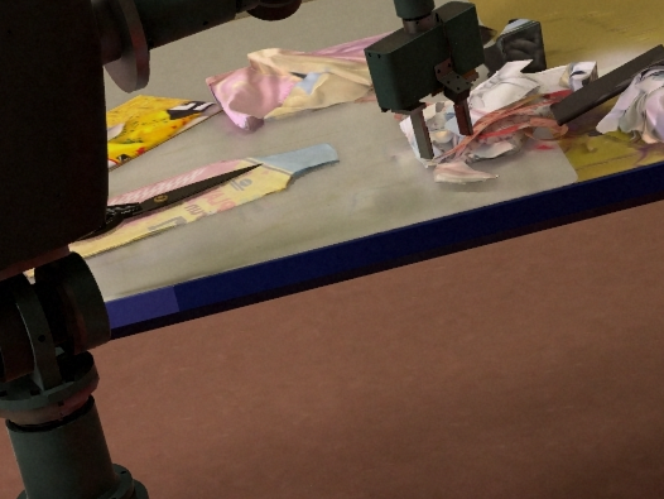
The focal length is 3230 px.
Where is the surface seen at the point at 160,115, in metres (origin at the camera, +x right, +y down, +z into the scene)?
(-0.228, -0.178, 4.297)

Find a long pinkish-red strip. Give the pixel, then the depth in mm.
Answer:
[528,132], 3937 mm

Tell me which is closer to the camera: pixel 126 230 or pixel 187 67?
pixel 126 230

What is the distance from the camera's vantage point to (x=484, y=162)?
154.46 inches

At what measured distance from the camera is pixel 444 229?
12.459 feet

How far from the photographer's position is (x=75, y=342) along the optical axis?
349.0cm

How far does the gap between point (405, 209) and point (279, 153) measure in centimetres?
29.6

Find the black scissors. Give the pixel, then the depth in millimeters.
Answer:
(111, 221), 3971 millimeters

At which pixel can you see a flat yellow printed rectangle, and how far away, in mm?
[159,118], 4289 mm

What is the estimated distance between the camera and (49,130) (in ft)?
11.132

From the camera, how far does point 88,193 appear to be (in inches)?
135.09

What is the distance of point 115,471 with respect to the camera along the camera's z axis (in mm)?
3617

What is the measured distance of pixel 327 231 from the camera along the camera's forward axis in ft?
12.580

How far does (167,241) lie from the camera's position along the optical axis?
3917 mm

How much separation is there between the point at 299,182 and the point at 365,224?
193 mm

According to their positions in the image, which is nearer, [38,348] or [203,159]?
[38,348]

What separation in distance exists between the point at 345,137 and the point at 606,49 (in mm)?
367

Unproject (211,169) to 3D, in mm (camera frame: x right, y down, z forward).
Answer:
(-153, -101, 4091)

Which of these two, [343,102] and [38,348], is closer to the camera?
[38,348]

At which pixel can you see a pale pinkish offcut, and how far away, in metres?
[457, 168], 3.886 metres

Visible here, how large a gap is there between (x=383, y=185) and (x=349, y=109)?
0.935 feet
